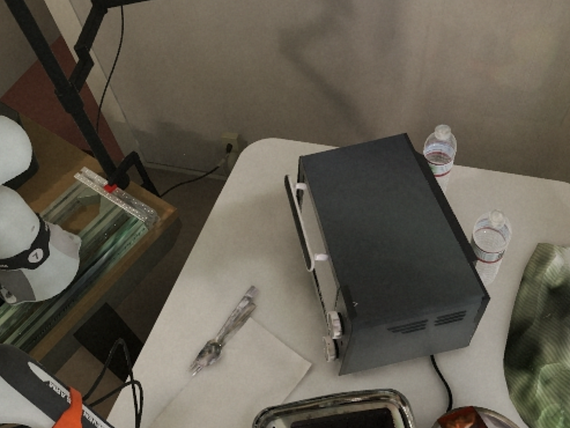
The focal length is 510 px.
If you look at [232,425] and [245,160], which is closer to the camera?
[232,425]

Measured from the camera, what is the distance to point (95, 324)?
114.4 centimetres

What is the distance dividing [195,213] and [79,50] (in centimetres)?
111.5

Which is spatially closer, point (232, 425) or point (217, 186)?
point (232, 425)

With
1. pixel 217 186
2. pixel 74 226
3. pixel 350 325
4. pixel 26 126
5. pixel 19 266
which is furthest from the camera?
pixel 217 186

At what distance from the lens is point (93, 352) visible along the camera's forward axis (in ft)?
3.880

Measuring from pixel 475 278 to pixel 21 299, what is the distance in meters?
0.844

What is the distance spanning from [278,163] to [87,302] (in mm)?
528

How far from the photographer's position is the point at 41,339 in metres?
1.013

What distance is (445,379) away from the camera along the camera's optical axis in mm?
883

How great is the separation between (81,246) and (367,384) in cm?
65.6

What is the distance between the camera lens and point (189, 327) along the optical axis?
98.9 cm

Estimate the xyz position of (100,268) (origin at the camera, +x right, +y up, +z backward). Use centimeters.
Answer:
(-39.0, -11.6, -106.2)

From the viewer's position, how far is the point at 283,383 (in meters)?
0.904

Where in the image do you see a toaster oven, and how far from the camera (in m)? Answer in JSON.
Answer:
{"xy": [427, 299], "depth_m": 0.756}

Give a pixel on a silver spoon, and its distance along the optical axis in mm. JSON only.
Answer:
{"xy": [206, 354], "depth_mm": 944}

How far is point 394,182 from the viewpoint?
0.890 meters

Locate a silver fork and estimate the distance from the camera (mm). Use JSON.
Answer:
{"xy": [237, 309], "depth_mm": 992}

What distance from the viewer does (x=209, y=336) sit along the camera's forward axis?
97.5 centimetres

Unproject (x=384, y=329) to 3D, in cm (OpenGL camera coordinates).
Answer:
(14.6, -16.9, -76.3)
